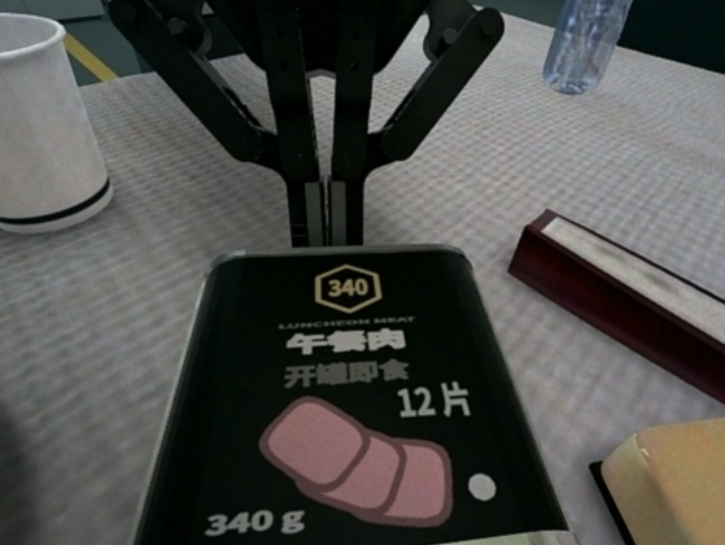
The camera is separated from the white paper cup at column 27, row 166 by 194 millimeters.
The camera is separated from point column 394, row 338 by 117 millimeters.
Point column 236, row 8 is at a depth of 124 millimeters.
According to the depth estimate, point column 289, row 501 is 88 millimeters from the camera.
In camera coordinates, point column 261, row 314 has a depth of 122 millimeters.
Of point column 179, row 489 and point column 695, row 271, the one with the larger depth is point column 695, row 271.
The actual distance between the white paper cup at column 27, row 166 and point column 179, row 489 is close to 181 millimeters.
